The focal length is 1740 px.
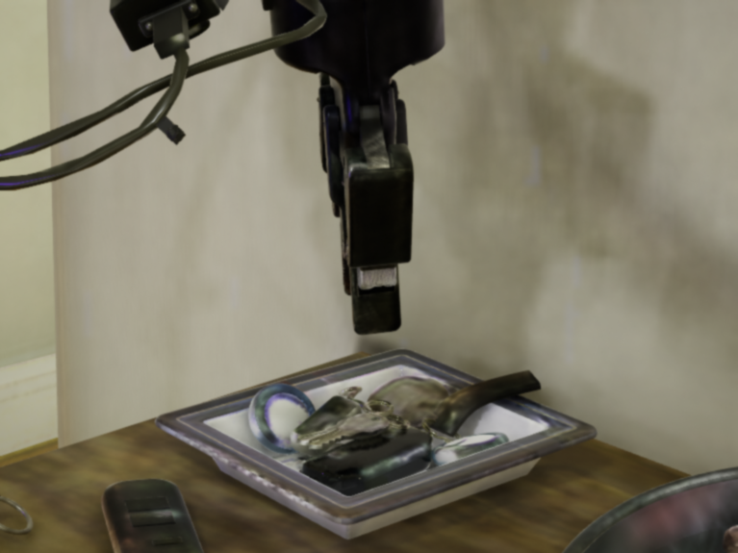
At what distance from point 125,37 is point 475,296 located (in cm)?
32.7

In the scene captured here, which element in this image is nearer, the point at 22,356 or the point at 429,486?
the point at 429,486

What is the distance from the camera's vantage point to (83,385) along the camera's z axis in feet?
3.997

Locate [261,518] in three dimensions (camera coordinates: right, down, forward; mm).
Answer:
(-49, 110, 786)

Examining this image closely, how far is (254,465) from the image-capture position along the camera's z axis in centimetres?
77.9

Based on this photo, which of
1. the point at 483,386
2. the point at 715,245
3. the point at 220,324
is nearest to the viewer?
the point at 715,245

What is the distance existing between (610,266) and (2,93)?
1825mm

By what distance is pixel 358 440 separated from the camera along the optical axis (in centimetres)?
82.3

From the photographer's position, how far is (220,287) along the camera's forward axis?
108.6 cm

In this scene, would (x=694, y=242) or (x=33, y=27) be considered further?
(x=33, y=27)

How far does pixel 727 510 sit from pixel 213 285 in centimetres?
45.4

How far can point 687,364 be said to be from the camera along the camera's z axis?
84.1 centimetres

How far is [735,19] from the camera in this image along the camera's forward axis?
0.784 meters

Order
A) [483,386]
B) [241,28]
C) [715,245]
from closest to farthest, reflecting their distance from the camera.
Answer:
[715,245], [483,386], [241,28]

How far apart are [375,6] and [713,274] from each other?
0.225m

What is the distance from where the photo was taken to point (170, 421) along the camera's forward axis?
0.824 m

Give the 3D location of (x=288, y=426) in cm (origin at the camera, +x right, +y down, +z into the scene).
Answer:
(-3.9, 7.3, 84.1)

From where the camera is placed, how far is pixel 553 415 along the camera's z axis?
0.846 m

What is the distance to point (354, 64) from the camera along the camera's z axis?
0.714m

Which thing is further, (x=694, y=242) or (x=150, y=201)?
(x=150, y=201)

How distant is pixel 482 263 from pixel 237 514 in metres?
0.213

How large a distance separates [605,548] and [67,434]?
0.642 meters

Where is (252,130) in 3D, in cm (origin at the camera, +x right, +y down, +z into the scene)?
(-6.9, -8.7, 103.5)
